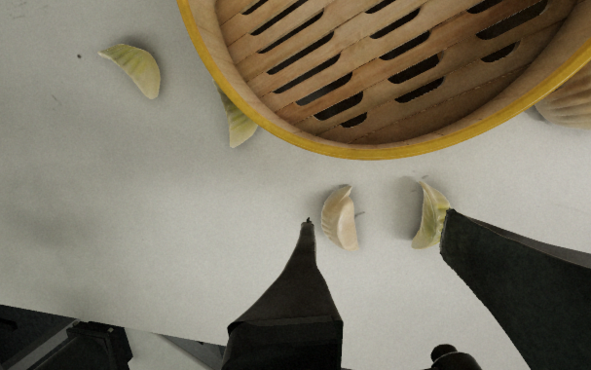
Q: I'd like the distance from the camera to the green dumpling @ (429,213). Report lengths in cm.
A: about 17.5 centimetres
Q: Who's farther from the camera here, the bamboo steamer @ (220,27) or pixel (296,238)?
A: pixel (296,238)
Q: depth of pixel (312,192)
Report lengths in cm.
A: about 21.6 centimetres
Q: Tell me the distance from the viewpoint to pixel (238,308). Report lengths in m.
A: about 0.280 metres
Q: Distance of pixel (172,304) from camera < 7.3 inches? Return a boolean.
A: false
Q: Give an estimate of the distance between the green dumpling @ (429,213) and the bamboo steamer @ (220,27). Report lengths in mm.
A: about 200 millimetres
